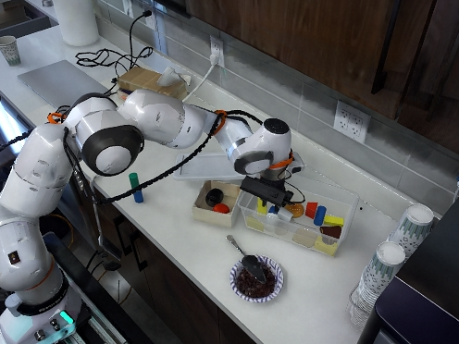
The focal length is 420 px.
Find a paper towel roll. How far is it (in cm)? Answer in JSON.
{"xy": [77, 10], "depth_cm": 206.1}
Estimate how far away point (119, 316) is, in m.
1.217
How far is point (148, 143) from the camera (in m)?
1.634
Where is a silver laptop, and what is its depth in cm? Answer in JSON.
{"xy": [51, 84], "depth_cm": 190.0}
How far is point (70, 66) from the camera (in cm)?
201.9
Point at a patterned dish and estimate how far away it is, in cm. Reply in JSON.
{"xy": [274, 285], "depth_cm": 117.6}
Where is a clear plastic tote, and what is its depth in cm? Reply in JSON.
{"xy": [291, 232], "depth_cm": 125.0}
